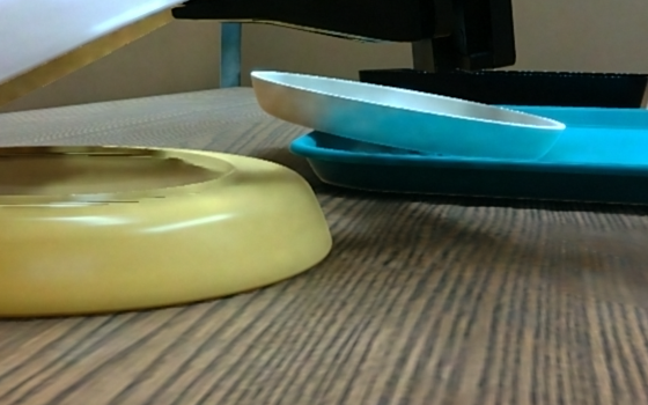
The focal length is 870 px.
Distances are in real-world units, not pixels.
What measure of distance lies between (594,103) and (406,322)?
2.092 ft

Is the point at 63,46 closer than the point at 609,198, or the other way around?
the point at 63,46

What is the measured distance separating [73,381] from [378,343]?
2.59 inches

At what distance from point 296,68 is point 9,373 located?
1392 millimetres

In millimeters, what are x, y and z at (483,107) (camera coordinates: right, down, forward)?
(105, -64, 592)

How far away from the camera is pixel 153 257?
207 mm

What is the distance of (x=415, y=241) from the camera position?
294 mm

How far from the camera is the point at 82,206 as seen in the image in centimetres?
21.5

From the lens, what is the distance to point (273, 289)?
227mm

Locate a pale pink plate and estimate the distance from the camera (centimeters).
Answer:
(93, 14), 20.9 centimeters

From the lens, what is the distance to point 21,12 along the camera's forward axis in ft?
0.659

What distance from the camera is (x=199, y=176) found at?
0.275m

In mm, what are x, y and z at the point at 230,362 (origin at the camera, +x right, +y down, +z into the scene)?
(-19, 32, 173)

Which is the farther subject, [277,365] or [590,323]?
[590,323]

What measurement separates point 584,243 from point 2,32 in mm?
198

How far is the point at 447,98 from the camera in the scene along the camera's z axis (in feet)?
1.987

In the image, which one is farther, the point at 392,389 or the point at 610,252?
the point at 610,252

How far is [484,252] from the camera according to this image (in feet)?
0.919
